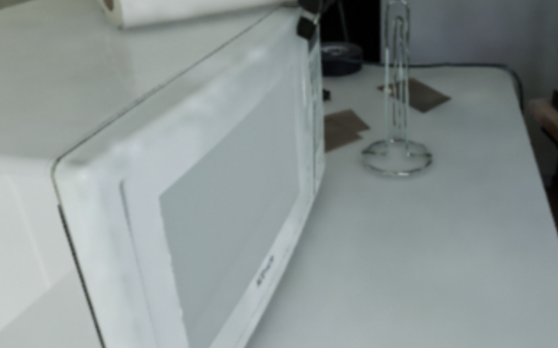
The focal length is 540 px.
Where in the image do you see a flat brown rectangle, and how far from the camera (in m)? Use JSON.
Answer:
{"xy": [431, 97], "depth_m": 1.166}

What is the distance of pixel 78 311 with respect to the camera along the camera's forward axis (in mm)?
407

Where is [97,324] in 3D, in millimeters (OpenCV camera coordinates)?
(-123, 103, 407)

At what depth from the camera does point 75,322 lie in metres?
0.415

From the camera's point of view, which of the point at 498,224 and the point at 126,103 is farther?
the point at 498,224

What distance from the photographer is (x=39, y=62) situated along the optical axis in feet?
1.728

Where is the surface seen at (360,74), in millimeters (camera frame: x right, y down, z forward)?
(212, -256, 1337)

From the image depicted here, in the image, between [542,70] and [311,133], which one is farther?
[542,70]

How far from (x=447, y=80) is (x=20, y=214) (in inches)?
42.68

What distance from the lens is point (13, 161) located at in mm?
357

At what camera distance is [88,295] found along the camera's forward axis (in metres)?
0.394

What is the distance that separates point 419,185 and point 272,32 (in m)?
0.404

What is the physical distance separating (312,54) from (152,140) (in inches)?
16.33

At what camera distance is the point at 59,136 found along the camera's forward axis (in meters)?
0.379

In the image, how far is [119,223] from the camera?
37.3cm

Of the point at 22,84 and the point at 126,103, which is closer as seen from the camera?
the point at 126,103

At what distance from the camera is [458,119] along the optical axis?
3.486 feet

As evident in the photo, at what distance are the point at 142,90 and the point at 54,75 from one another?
0.096m
